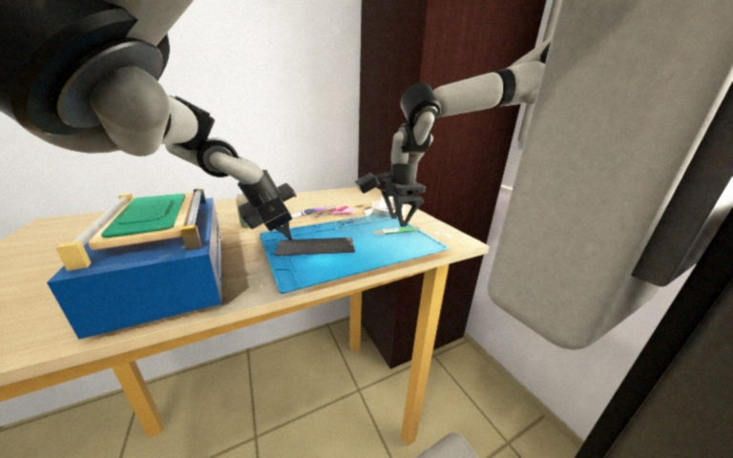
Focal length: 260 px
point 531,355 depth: 108.0 cm
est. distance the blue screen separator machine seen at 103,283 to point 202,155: 20.6 cm
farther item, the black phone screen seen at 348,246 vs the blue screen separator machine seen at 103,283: the black phone screen
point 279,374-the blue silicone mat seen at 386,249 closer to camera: the blue silicone mat seen at 386,249
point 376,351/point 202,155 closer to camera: point 202,155
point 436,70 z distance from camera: 75.8 cm
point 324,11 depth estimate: 92.8 cm
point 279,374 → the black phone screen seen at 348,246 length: 97.2 cm
